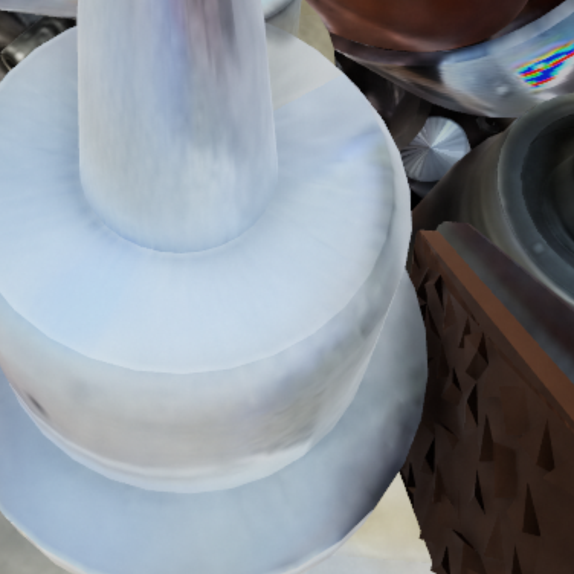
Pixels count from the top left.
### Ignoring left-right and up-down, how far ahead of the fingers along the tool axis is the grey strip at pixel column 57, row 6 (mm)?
About 180 mm.

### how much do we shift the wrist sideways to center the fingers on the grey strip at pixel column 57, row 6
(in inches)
Left by 1.9 in.

